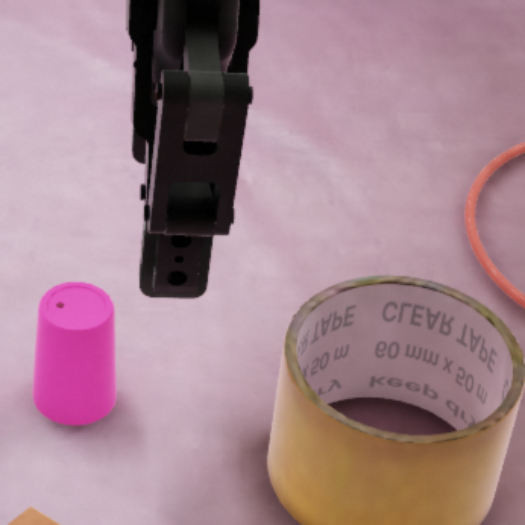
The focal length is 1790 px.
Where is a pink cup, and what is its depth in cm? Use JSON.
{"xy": [61, 377], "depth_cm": 65.0}
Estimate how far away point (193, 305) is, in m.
0.72
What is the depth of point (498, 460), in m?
0.63
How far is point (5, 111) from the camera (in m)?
0.80
